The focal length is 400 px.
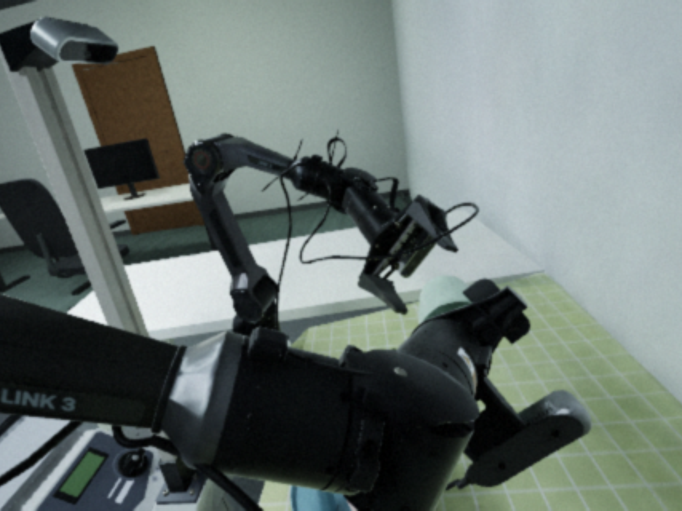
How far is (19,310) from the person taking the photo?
0.153m

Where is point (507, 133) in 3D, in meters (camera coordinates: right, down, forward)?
(0.479, -0.354, 1.182)

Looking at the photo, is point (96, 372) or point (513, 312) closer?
point (96, 372)

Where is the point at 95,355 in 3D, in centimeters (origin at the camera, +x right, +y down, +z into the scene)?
(-9.4, 3.8, 14.7)

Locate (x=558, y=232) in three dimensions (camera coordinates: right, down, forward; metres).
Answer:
(0.488, -0.052, 0.928)

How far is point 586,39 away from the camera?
0.717 metres

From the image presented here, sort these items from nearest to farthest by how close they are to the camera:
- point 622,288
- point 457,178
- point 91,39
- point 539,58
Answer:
point 91,39 < point 622,288 < point 539,58 < point 457,178

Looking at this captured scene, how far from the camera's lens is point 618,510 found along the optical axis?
468 millimetres

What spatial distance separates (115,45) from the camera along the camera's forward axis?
388 mm

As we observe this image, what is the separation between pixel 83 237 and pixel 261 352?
354 millimetres

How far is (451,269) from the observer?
3.646ft

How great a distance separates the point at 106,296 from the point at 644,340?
0.788 meters

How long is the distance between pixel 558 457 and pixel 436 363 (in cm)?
44.3

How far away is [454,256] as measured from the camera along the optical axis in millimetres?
1188

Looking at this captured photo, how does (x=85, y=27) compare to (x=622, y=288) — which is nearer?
(x=85, y=27)

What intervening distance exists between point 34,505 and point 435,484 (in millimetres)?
626

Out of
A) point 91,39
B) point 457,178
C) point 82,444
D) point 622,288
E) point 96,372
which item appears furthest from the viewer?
point 457,178

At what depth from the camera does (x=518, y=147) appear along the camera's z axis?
1.108m

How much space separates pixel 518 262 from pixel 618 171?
1.446 feet

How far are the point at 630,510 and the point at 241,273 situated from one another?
636 mm

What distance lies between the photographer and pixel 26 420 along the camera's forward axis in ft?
2.169

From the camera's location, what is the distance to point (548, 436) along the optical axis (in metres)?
0.268

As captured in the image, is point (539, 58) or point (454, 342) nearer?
point (454, 342)
